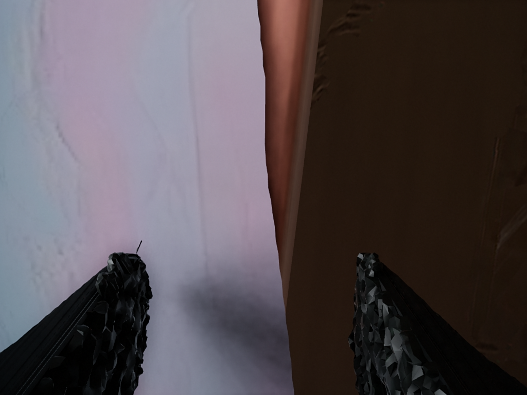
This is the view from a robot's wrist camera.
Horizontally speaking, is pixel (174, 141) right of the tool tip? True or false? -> false
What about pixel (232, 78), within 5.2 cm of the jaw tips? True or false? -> true
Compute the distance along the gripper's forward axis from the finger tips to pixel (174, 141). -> 22 mm
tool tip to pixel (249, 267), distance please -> 6 mm
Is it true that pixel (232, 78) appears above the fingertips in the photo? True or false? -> true
